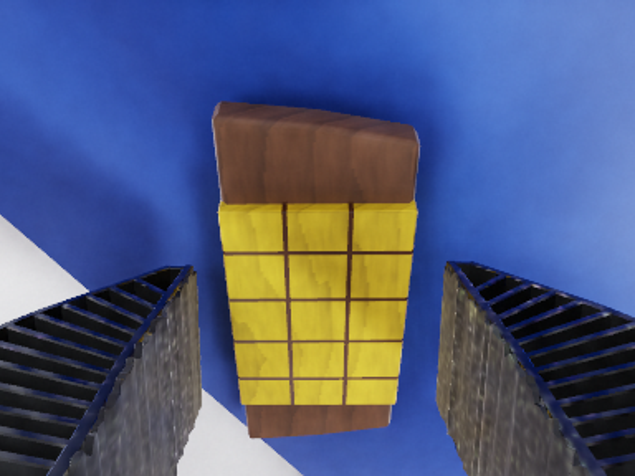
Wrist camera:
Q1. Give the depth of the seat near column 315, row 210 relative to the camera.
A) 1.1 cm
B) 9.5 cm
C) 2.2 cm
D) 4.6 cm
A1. B)

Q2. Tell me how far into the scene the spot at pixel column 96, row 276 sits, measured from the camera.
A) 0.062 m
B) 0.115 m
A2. B)

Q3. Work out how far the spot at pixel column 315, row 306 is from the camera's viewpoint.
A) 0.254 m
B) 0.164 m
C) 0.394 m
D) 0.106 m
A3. D)

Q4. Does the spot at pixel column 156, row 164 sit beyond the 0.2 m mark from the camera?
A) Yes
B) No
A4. B)

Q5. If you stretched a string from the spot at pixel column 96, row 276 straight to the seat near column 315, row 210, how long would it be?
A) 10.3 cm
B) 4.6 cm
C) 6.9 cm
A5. B)

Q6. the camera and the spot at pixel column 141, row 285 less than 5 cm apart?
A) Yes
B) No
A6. B)

